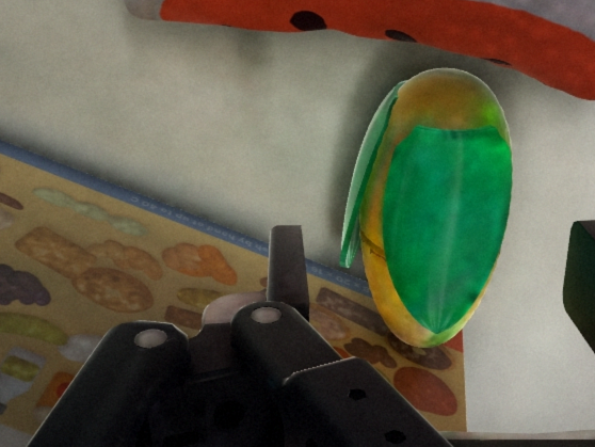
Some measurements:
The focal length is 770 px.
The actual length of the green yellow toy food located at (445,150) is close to 7.6 centimeters.
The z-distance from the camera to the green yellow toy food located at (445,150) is 18.4 centimeters.
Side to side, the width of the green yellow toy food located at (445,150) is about 4.2 centimeters.
